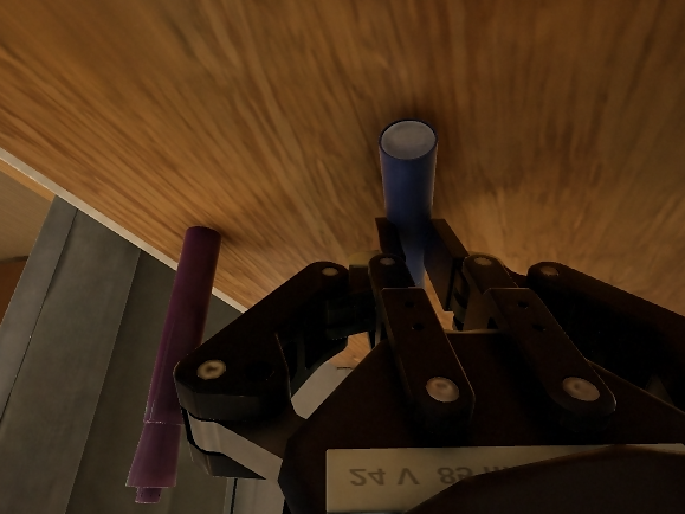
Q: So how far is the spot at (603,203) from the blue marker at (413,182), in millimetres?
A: roughly 101 millimetres
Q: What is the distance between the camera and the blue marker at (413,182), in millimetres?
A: Its depth is about 133 millimetres.
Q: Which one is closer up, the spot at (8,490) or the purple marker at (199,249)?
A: It's the purple marker at (199,249).
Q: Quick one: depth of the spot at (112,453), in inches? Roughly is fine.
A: Its depth is about 14 inches.
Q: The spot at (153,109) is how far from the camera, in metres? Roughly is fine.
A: About 0.14 metres.
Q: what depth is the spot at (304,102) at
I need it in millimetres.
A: Depth: 133 millimetres.
